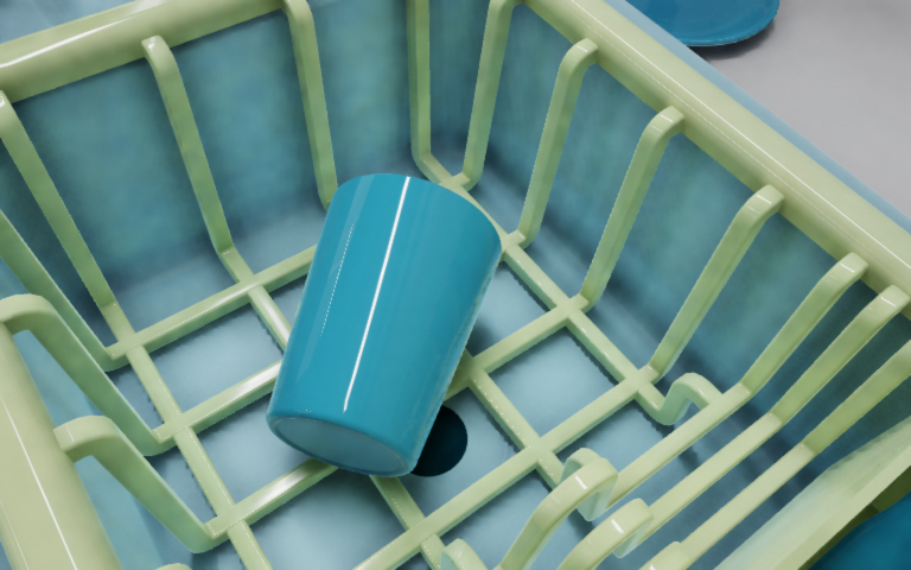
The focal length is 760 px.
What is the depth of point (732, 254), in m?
0.144
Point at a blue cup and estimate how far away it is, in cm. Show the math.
Pixel: (371, 258)
Edges: (336, 466), (431, 181)
Size in pixels = sqrt((431 - 336)^2 + (466 - 181)^2) = 300 px
Physical size: about 6.2 cm
Distance from the camera = focal length * physical size / size in pixels = 760 * 6.2 / 300 = 15.7 cm
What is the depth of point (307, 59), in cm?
17.0
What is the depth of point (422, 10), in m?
0.181
